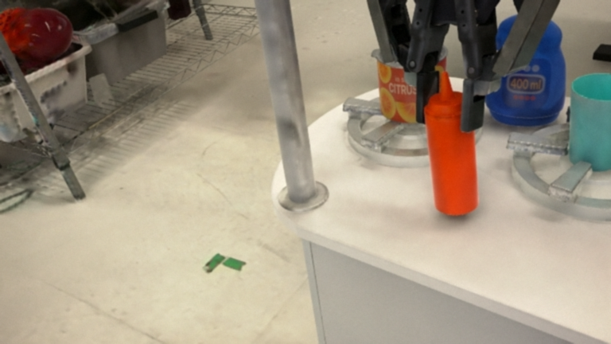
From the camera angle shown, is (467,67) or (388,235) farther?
(388,235)

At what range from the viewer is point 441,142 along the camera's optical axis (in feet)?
1.446

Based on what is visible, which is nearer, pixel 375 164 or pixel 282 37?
pixel 282 37

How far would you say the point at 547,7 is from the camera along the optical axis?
37.6cm

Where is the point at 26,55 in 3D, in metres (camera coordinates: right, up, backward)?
(-0.625, 0.261, -1.367)

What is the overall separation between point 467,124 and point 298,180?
151 millimetres

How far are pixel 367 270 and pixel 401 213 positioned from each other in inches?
2.15

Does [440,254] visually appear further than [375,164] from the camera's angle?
No

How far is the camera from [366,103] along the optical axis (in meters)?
0.615

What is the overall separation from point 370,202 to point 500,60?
0.174 meters

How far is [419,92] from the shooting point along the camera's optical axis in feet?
1.461

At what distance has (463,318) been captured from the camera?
45.1 cm

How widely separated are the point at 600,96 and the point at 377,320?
0.260 meters

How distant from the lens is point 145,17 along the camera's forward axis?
155.7 cm

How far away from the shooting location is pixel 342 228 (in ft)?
1.622

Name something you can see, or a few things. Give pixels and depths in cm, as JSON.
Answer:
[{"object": "orange-red ketchup bottle", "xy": [453, 177], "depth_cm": 45.3}]

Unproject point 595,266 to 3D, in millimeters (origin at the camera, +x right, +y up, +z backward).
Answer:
(202, -66, -425)

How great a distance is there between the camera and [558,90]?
56.1 cm
